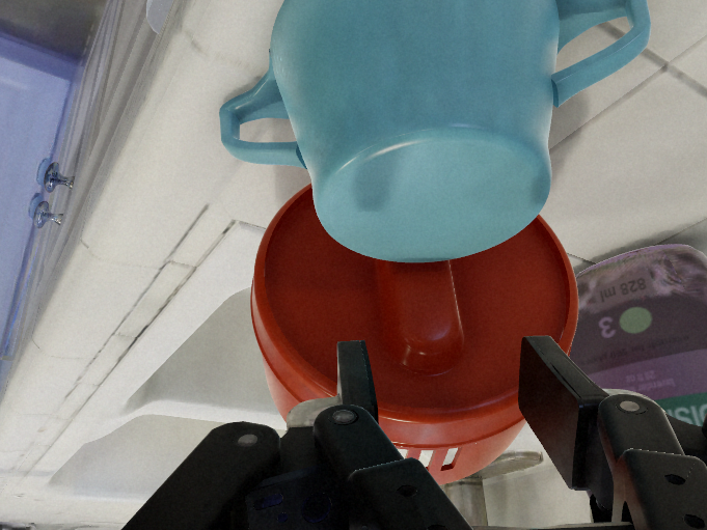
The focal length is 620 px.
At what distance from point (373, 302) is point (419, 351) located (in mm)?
30

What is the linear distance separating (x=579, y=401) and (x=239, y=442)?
7.0 centimetres

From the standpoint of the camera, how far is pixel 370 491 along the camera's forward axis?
0.090 m

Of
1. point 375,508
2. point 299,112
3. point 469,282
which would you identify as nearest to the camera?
point 375,508

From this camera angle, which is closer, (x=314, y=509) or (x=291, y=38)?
(x=314, y=509)

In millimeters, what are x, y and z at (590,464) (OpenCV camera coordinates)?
(49, 41, 129)

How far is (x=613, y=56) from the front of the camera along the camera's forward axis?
0.182 metres

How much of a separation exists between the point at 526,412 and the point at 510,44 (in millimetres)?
98

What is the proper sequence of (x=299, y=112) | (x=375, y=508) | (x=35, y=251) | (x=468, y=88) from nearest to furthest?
(x=375, y=508), (x=468, y=88), (x=299, y=112), (x=35, y=251)

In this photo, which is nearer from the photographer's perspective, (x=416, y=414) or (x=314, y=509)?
(x=314, y=509)

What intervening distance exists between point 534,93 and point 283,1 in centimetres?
8.2

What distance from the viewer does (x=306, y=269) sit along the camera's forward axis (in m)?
0.233

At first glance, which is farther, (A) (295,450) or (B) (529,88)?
(B) (529,88)

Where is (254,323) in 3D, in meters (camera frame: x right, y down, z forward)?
(-0.036, 0.021, 0.229)

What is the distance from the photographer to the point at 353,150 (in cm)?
16.1

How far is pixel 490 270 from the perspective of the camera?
0.778 feet

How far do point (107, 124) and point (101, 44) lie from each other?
48.8cm

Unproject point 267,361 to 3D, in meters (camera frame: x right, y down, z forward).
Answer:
(-0.031, 0.034, 0.221)

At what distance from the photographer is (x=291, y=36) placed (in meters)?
0.188

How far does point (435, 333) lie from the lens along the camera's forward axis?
206 mm

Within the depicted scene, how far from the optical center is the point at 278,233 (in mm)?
241

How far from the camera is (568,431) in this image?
13.4 cm
